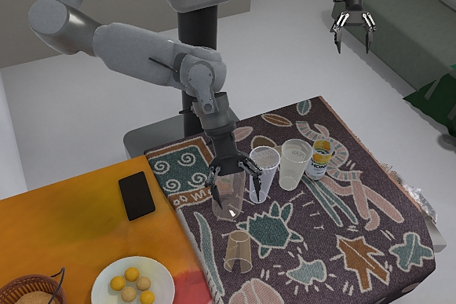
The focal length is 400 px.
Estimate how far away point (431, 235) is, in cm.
143.3
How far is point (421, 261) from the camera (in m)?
1.06
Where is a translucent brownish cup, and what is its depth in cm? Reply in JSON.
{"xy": [238, 240], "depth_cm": 100.8}
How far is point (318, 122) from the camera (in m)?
1.35
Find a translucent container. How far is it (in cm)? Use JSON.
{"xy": [301, 151], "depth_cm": 112.5}
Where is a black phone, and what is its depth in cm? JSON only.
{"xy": [136, 188], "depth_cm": 116.9}
